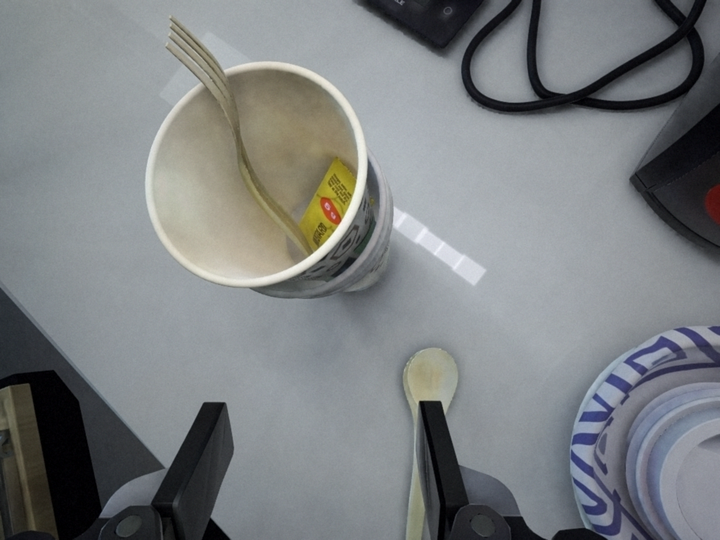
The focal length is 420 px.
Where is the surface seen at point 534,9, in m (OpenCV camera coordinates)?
(0.131, -0.196, 0.315)

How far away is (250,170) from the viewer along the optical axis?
0.191 m

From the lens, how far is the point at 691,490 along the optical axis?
20.5 cm

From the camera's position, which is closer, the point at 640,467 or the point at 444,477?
the point at 444,477

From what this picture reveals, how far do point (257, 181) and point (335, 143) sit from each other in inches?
1.61

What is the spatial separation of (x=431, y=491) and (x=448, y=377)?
0.635 ft

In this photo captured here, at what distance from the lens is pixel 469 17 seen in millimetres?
320

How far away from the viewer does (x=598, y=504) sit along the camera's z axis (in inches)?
8.45

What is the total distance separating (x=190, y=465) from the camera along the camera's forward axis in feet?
0.349

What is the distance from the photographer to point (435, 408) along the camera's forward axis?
0.412ft

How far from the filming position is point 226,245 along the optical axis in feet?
0.650

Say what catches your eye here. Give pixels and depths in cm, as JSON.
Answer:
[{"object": "black power cord", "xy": [680, 21], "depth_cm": 29.7}, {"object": "cream fork", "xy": [262, 199], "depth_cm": 19.4}, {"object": "cream spoon", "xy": [436, 382], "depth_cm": 29.8}]

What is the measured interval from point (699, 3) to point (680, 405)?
0.862 feet

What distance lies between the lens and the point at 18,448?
0.451 metres

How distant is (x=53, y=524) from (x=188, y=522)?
1.653ft

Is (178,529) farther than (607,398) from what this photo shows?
No

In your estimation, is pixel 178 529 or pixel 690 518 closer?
pixel 178 529

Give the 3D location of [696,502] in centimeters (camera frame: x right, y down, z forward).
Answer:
(16.4, 11.3, 20.4)
